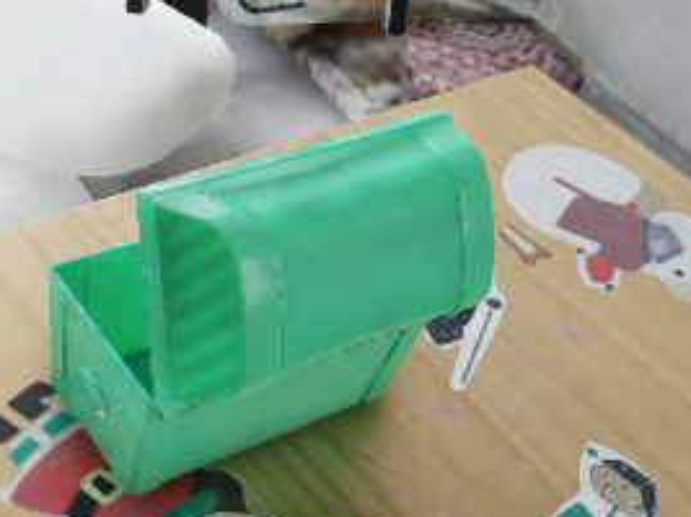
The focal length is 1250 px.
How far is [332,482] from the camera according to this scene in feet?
1.634

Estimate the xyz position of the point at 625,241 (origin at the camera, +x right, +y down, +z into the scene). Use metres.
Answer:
(0.142, -0.009, 0.670)

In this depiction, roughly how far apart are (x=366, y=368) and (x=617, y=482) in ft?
0.383

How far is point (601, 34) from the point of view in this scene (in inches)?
71.47

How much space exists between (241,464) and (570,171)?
299 mm

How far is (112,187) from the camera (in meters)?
1.463

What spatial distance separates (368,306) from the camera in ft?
1.385

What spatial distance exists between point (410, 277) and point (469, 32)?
1330 millimetres

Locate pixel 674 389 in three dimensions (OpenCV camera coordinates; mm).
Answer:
(146, 59, 592)

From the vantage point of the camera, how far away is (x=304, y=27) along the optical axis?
1685 millimetres

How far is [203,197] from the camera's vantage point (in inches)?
15.69

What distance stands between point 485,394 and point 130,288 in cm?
16.6

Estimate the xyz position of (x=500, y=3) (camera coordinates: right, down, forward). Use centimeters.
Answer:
(20.7, -34.5, 173.7)

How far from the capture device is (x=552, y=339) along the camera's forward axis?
59.7 cm

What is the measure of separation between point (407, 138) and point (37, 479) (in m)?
0.187

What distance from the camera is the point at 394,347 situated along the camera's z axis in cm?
51.0

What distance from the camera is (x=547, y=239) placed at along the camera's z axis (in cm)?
65.6
